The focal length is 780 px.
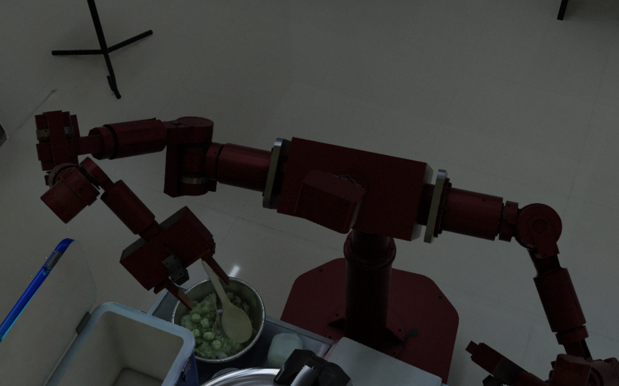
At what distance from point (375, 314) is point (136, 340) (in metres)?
0.86

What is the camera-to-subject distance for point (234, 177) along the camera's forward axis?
171.9 centimetres

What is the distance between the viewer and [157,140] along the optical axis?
1.65 meters

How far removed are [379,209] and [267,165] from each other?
0.889 ft

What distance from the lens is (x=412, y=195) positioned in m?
1.58

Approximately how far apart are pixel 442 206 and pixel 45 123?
0.80 metres

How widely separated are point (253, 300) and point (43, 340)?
0.54 m

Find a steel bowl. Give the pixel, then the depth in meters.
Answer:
(259, 321), 1.817 meters

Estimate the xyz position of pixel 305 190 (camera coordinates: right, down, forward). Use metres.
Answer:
(-0.006, -0.004, 1.409)

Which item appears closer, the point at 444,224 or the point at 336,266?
the point at 444,224

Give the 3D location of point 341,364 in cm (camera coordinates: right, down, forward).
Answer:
(7.1, 38.7, 177.1)

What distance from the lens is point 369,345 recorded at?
244.1cm

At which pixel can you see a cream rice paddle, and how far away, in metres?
[240, 330], 1.806 metres

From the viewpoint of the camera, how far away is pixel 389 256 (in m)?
2.12

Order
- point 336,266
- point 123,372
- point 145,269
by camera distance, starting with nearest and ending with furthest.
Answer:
1. point 145,269
2. point 123,372
3. point 336,266

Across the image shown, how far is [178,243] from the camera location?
1.32m

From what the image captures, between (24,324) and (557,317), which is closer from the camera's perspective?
(24,324)

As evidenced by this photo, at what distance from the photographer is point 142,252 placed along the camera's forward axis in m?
1.32

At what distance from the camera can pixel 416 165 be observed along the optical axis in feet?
5.20
